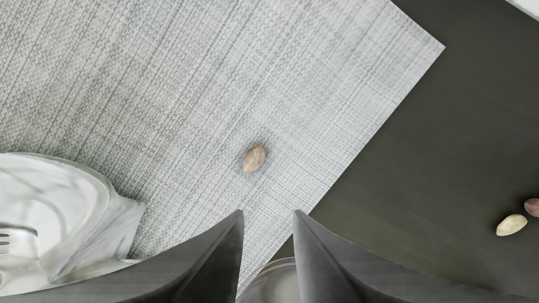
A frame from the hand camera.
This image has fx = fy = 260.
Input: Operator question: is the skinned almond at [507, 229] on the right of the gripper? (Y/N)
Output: Y.
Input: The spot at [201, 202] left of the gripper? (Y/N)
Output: Y.
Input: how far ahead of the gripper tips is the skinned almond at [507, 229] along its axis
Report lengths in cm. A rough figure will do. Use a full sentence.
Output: In the gripper's forward direction, the gap from the tips to the skinned almond at [507, 229] measures 4 centimeters.
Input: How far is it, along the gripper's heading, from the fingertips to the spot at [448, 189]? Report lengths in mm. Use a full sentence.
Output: The approach depth from the fingertips to the spot at [448, 189] is about 56 millimeters.
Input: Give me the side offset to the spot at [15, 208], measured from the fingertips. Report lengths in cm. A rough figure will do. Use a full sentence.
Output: The lateral move that lines the hand up with the spot at [15, 208] is 16 centimeters left.
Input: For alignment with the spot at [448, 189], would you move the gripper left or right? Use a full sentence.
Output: Horizontally, the spot at [448, 189] is offset from the gripper to the right.
